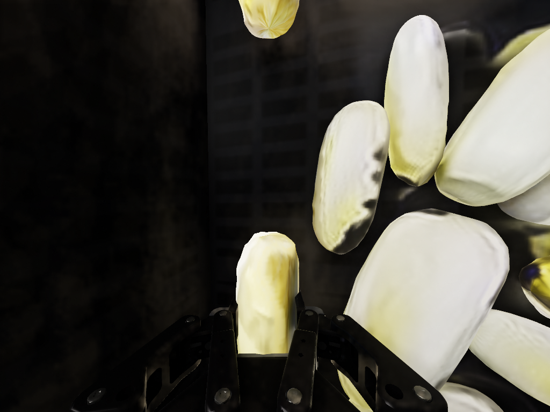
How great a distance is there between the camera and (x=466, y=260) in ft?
0.33

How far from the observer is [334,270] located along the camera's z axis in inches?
6.92

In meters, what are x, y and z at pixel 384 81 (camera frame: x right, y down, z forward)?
(0.090, -0.103, 0.157)

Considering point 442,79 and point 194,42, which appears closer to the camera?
point 442,79

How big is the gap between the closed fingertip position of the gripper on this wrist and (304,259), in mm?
47

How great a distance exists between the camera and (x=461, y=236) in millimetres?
106

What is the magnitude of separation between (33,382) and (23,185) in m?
0.09

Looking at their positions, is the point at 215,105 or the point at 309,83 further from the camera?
the point at 215,105

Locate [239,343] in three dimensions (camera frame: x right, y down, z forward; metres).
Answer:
(-0.025, 0.099, 0.137)

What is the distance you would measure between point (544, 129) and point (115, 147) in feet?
0.79

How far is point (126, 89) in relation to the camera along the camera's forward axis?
123 mm

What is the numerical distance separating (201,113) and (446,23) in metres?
0.21

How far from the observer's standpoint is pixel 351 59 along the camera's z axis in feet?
0.53

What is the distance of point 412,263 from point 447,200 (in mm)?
74

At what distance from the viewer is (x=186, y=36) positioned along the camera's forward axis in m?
0.17

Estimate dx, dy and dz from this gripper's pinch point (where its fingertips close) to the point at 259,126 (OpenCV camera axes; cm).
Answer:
(-1.0, -15.9, 1.9)

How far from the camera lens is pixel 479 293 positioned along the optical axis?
0.326 ft

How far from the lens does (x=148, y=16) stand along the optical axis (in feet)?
0.45

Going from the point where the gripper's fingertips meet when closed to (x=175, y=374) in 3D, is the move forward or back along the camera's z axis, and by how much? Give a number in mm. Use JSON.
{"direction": "back", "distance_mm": 64}

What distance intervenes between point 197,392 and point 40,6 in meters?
0.18

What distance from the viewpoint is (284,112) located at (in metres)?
0.18

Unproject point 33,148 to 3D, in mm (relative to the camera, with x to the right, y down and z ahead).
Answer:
(-107, -25, 85)

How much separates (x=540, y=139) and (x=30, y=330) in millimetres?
264

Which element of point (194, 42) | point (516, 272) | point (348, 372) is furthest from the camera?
point (194, 42)

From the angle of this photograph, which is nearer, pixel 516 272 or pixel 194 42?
pixel 516 272

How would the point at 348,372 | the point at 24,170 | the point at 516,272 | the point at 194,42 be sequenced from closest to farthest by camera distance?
the point at 24,170
the point at 348,372
the point at 516,272
the point at 194,42

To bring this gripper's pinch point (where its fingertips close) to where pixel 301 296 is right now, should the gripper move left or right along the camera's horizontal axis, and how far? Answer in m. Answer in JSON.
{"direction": "right", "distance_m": 0.026}
